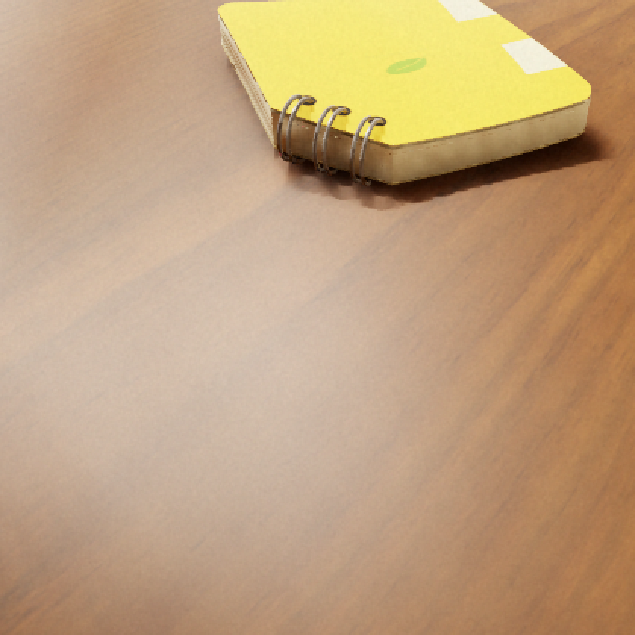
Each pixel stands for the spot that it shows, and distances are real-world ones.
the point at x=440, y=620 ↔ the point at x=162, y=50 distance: 17.3 cm.
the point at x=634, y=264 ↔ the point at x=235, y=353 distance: 8.2 cm.
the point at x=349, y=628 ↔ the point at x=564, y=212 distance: 9.9 cm.
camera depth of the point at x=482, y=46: 16.7 cm.
